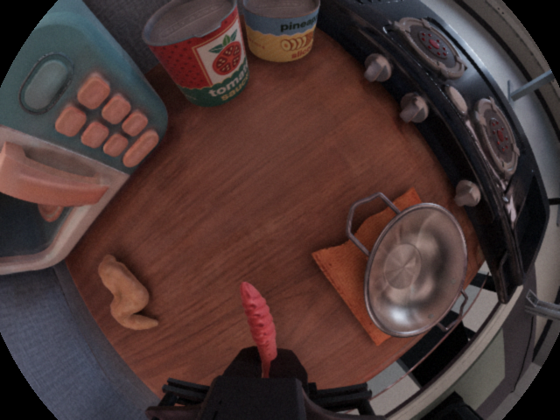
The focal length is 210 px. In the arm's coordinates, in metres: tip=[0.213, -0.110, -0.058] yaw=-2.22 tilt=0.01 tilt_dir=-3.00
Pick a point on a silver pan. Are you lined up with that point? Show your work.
Silver pan: at (421, 255)
Spot straight below the gripper: (270, 328)
Error right in the picture ≈ 0.127 m
Error up in the picture ≈ 0.058 m
Picture right, in the arm's axes = (cos(yaw), sin(yaw)) = (cos(-2.22), sin(-2.22)) = (-0.605, -0.797)
Picture up, in the arm's axes = (-sin(yaw), cos(yaw)) = (0.797, -0.605)
Move = error right × picture right + error up × picture up = 0.127 × (-0.605, -0.797) + 0.058 × (0.797, -0.605) = (-0.031, -0.136) m
Goal = tip + move = (0.213, -0.110) + (-0.031, -0.136) = (0.182, -0.246) m
Length of the move = √((-0.031)² + (-0.136)²) = 0.139 m
Lined up (within 0.02 m)? 0.139 ≥ 0.02, so no
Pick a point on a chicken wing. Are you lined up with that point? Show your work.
Chicken wing: at (122, 284)
Spot straight below the gripper: (270, 328)
Error right in the picture ≈ -0.123 m
Error up in the picture ≈ 0.033 m
Picture right, in the arm's axes = (cos(yaw), sin(yaw)) = (cos(-2.22), sin(-2.22)) = (-0.605, -0.797)
Picture up, in the arm's axes = (-sin(yaw), cos(yaw)) = (0.797, -0.605)
Move = error right × picture right + error up × picture up = -0.123 × (-0.605, -0.797) + 0.033 × (0.797, -0.605) = (0.101, 0.078) m
Goal = tip + move = (0.213, -0.110) + (0.101, 0.078) = (0.314, -0.032) m
Length of the move = √(0.101² + 0.078²) = 0.128 m
Lined up (within 0.02 m)? 0.128 ≥ 0.02, so no
